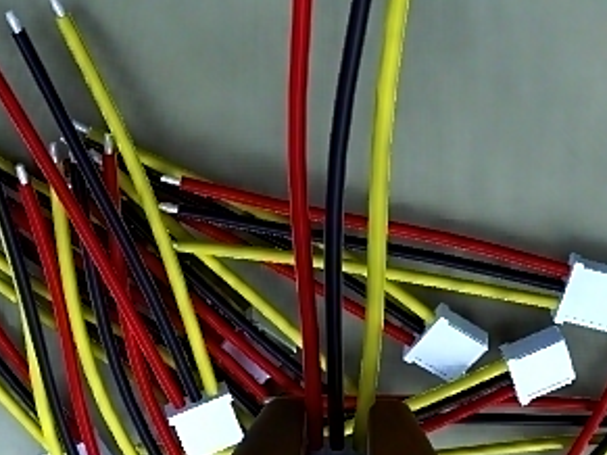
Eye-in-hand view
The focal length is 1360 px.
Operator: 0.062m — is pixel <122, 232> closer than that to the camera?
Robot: no
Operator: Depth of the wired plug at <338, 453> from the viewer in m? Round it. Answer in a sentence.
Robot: From the viewpoint of this photo, the wired plug at <338, 453> is 0.11m away.
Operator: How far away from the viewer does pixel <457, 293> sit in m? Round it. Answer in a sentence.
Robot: The distance from the camera to pixel <457, 293> comes out to 0.14m.
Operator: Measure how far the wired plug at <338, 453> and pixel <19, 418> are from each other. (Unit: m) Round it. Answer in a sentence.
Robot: The direct distance between the wired plug at <338, 453> and pixel <19, 418> works out to 0.05m.
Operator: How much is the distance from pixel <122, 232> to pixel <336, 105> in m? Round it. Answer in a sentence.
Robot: From pixel <122, 232> to pixel <336, 105> it is 0.04m.
